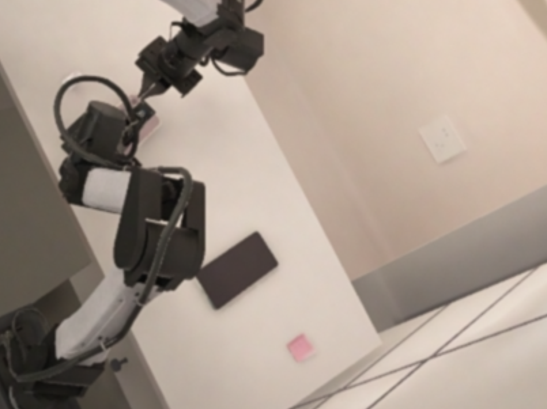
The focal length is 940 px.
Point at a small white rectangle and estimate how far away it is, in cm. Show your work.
Location: (448, 146)
Edge pixels: (431, 121), (451, 156)
Size in the image = √((451 - 431)² + (156 - 121)²) = 40 px
True size ≈ 8.7 cm
Distance from the camera = focal length · true size / size in the image = 940 · 8.7 / 40 = 204.4 cm
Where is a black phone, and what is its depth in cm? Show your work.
Location: (252, 256)
Edge pixels: (223, 252), (247, 288)
Size in the image = √((247 - 223)² + (288 - 252)²) = 43 px
True size ≈ 7.4 cm
Distance from the camera = focal length · true size / size in the image = 940 · 7.4 / 43 = 161.8 cm
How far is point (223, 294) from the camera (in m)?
1.60
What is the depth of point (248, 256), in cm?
166.5
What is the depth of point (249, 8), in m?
1.57
